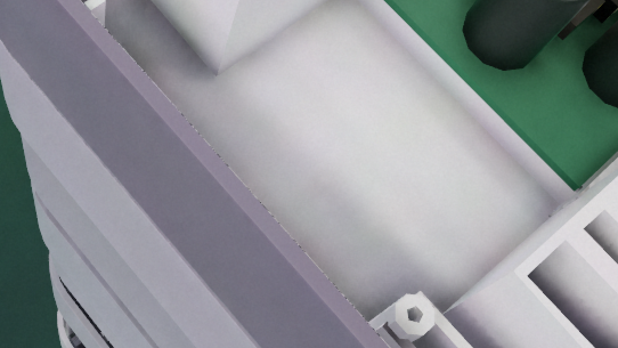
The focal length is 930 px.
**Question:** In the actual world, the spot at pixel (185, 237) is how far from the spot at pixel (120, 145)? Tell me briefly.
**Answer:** About 1.1 centimetres, straight-line.

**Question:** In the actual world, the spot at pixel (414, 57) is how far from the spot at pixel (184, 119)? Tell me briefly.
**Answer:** About 4.0 centimetres, straight-line.

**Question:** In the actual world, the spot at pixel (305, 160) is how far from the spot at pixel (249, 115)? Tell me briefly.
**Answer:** About 0.7 centimetres, straight-line.

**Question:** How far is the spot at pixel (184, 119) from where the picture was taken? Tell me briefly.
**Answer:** It's 7.1 centimetres away.

